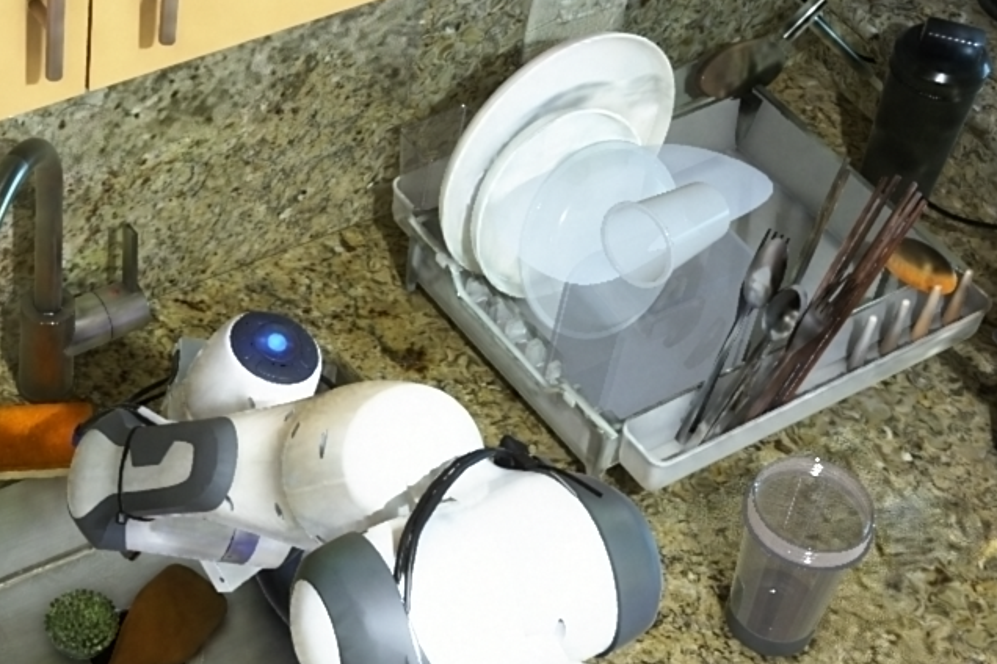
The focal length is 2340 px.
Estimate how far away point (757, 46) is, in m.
2.326
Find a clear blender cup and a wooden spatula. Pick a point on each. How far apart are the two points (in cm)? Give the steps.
Clear blender cup: pixel (779, 594), depth ≈ 187.7 cm
Wooden spatula: pixel (174, 614), depth ≈ 211.7 cm
Gap in the image plane ≈ 49.2 cm
Depth gap = 211.7 − 187.7 = 24.0 cm
Straight-line distance = √(gap in the image plane² + depth gap²) = √(49.2² + 24.0²) = 54.7 cm
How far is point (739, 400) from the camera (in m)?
2.058
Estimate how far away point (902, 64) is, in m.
2.213
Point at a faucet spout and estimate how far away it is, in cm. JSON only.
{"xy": [47, 215], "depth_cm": 194.1}
